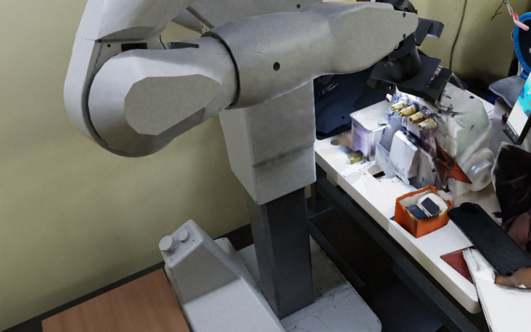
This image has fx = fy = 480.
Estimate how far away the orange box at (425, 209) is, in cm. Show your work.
Actual size ≈ 11.9 cm
Endpoints: (396, 222), (452, 199)
Size in the image = √((452 - 396)² + (222 - 199)²) = 61 px
Distance from the camera = focal length × actual size / size in the image = 480 × 11.9 / 61 = 93.6 cm
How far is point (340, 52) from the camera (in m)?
0.634
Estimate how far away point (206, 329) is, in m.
1.194
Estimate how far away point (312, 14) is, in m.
0.621
